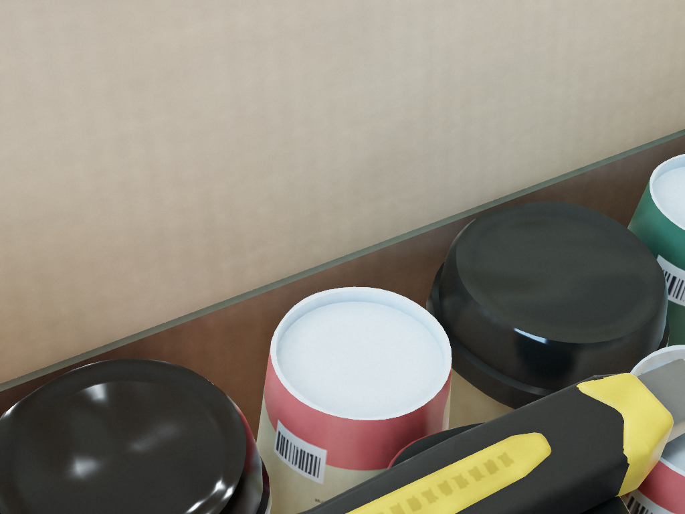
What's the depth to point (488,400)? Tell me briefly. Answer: From where the picture was taken, point (488,400) is about 0.370 m away.
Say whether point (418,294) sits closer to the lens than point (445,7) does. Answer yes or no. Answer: No.
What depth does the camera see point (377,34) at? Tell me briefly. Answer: Point (377,34) is at a depth of 0.352 m.
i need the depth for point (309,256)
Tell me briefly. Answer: The distance between the lens and point (309,256) is 0.378 m.
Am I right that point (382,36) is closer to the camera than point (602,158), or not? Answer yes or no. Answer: Yes.
